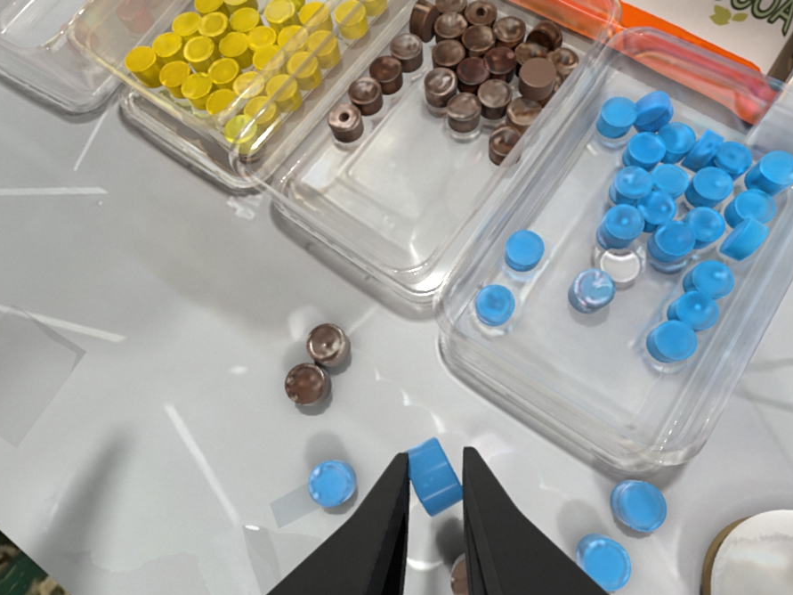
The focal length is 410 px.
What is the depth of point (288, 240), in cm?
22.2
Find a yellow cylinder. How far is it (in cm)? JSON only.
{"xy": [149, 61], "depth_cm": 23.8}
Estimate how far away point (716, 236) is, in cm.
19.3
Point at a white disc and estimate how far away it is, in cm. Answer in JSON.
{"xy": [627, 265], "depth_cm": 19.9}
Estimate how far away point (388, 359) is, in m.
0.20
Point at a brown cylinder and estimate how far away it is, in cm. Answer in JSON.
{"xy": [340, 125], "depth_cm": 22.3}
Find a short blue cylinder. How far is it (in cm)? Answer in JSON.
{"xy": [433, 466], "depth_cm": 10.9}
